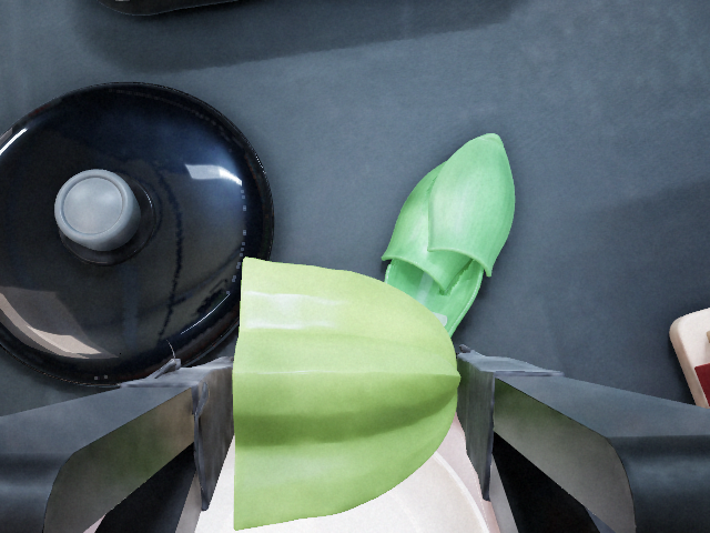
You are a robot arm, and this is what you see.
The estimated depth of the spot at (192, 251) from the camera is 262 millimetres.
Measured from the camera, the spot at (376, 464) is 130 millimetres away.
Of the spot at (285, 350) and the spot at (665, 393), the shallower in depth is the spot at (285, 350).
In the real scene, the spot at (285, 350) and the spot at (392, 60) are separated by 199 millimetres, point to point.
